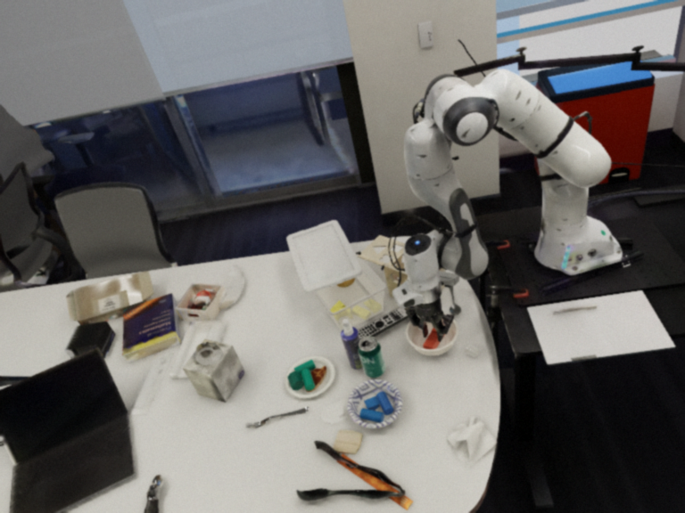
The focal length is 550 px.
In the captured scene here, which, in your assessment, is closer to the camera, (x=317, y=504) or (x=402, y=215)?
(x=317, y=504)

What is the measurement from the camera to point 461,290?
70.15 inches

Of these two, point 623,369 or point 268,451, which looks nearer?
point 268,451

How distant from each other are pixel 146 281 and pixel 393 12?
1663 mm

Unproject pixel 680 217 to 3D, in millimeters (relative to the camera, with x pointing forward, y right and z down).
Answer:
(1636, 1014, -116)

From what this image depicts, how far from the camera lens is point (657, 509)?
1.855 m

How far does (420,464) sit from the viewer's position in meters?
1.356

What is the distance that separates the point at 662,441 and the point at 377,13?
2.164 metres

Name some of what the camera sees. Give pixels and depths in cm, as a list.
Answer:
- small box (182, 305): 194.9 cm
- blue book (151, 329): 188.6 cm
- black laptop (53, 439): 161.9 cm
- white bin lid (311, 258): 187.5 cm
- white rectangular slab (598, 316): 140.0 cm

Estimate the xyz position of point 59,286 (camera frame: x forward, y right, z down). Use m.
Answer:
(2.279, -1.181, 0.125)

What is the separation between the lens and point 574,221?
1406mm

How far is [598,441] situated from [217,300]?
152.4 cm

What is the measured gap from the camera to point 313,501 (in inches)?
52.73

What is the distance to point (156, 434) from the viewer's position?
159.4 cm

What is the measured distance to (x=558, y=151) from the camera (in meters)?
1.247

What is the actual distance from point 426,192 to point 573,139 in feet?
1.142

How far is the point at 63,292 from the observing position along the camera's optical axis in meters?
2.238
